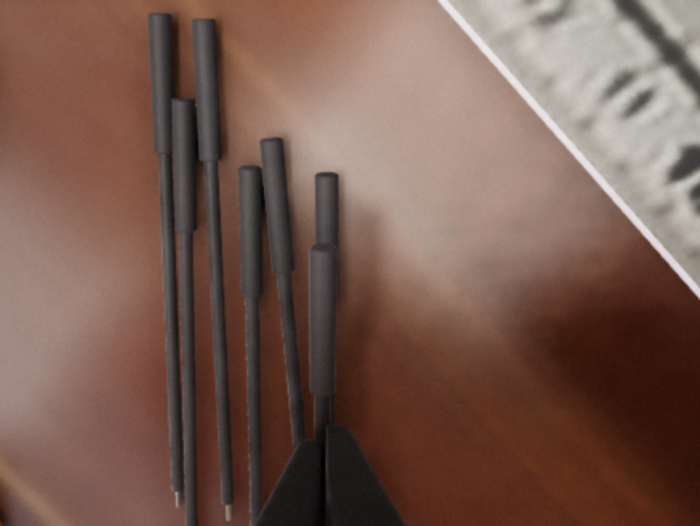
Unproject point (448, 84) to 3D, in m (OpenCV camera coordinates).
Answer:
(0.015, -0.026, 0.108)

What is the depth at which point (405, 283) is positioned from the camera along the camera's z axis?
0.391 ft

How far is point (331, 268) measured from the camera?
0.316 ft

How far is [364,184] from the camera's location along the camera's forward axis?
0.12 metres

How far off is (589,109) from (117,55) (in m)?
0.09

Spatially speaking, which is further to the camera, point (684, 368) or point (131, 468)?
point (131, 468)

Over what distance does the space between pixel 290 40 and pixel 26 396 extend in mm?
91

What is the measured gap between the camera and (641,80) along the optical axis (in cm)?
6.2

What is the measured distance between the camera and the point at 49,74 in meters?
0.12

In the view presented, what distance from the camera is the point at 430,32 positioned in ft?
0.35

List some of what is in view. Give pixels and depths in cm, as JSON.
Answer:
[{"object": "thin black rod", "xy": [183, 158], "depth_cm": 11.9}]

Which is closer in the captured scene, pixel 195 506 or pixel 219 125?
pixel 219 125

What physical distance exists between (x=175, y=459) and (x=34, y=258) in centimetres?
4.7

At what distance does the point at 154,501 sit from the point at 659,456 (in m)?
0.10

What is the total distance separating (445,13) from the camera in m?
0.11

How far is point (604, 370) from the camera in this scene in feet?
0.38

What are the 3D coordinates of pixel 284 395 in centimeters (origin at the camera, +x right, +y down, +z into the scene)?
(-1.2, 2.4, 13.1)
